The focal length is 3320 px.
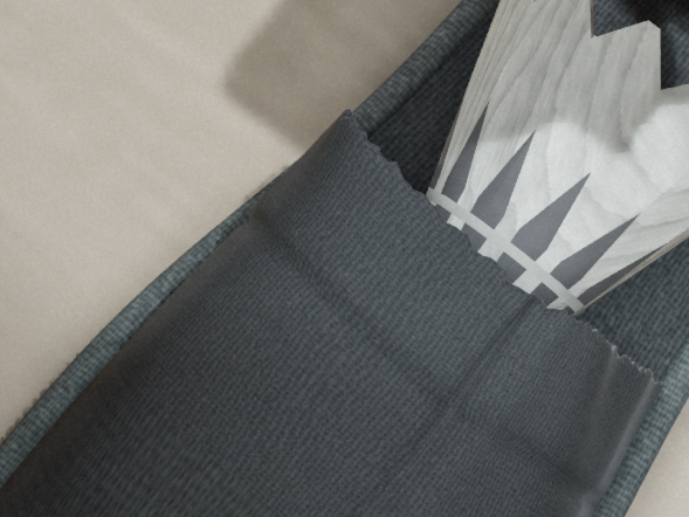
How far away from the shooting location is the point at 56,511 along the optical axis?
1.951ft

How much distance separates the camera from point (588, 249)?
0.610 meters

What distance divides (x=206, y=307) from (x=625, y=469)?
0.093 m

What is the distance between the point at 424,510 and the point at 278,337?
4.0 centimetres

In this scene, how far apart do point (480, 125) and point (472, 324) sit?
4.6cm

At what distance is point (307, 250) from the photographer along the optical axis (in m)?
0.587

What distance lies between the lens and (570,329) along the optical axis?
1.927ft

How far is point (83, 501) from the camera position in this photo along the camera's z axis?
1.940 feet

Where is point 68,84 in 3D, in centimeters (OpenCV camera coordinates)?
(-5.6, -3.5, 67.1)

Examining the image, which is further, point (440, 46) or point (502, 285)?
point (440, 46)

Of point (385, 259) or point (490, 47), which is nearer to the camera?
point (385, 259)

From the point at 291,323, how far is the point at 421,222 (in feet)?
0.095

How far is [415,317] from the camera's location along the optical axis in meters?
0.583

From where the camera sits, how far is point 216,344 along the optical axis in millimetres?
589

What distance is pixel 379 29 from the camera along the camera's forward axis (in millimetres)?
678

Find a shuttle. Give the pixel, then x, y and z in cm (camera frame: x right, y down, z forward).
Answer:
[641, 172], at (5.4, -1.6, 60.5)

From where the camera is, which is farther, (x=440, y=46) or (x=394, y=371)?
(x=440, y=46)

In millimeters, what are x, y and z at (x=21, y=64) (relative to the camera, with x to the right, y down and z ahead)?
(-65, -39, 672)
